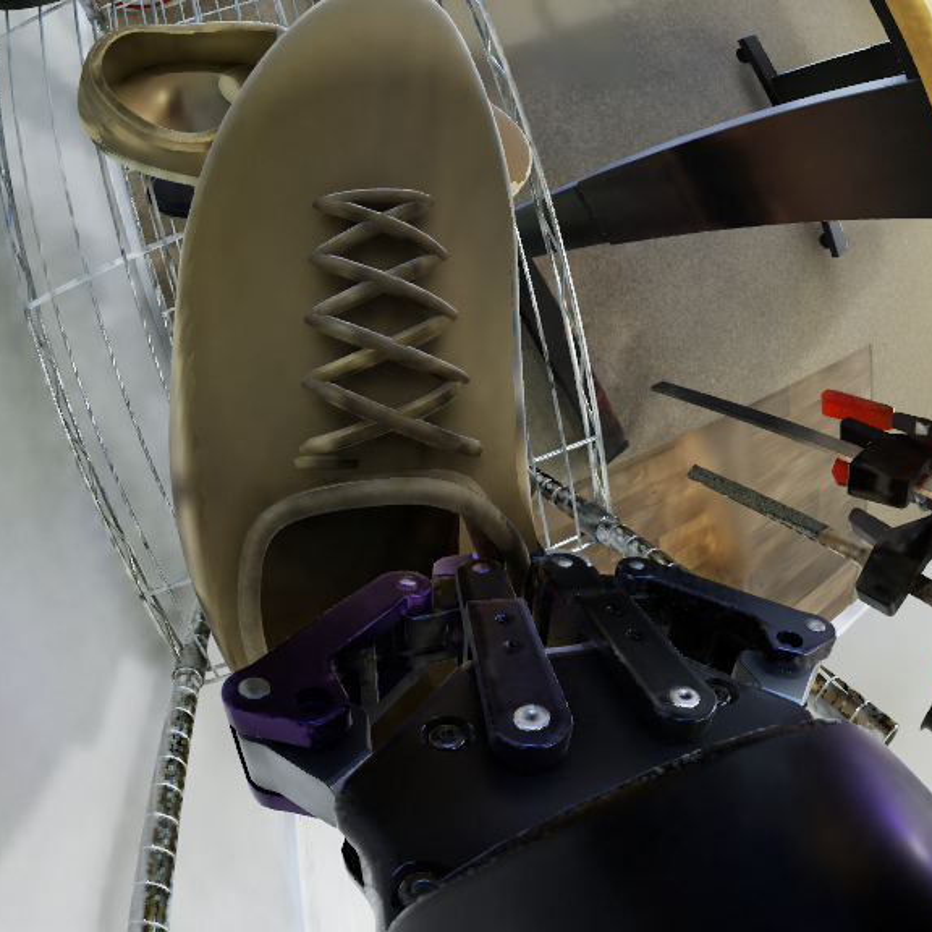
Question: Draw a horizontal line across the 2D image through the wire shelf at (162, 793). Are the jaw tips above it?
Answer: Yes.

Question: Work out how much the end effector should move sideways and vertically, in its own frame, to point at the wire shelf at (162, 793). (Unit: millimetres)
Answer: It's 175 mm left and 191 mm down in the gripper's frame.

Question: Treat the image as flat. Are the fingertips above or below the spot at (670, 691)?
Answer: The fingertips appear above the spot at (670, 691) in the image.

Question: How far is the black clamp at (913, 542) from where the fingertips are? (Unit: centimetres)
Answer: It measures 33.6 cm.

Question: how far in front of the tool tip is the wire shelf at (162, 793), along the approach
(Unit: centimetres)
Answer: Close to 3.4 cm.

